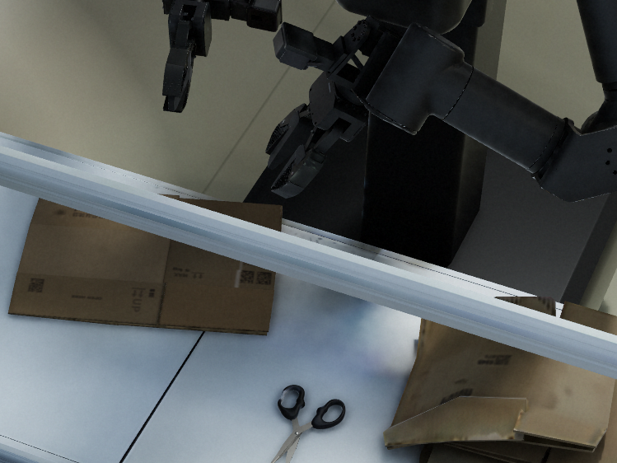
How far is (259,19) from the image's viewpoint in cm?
274.9

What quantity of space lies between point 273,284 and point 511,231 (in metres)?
0.627

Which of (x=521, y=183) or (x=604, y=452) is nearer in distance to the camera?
(x=604, y=452)

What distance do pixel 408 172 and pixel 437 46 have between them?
0.580 metres

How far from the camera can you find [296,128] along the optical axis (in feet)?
7.983

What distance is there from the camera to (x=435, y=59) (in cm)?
221.6

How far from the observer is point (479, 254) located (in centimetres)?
290.4

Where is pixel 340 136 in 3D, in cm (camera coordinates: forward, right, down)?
(237.5, 4.1, -12.1)

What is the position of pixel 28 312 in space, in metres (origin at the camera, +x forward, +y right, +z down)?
(2.389, -0.358, 0.104)

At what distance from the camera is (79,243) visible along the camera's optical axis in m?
2.483

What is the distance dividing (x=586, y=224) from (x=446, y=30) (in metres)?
0.668

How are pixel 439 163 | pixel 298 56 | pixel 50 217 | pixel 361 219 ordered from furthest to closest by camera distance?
pixel 361 219 > pixel 439 163 > pixel 50 217 > pixel 298 56

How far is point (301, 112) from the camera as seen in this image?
2443 millimetres

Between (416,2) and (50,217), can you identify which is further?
(50,217)

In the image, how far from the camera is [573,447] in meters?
2.117

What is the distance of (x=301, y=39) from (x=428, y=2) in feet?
0.574

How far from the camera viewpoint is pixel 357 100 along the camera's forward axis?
2.354 m
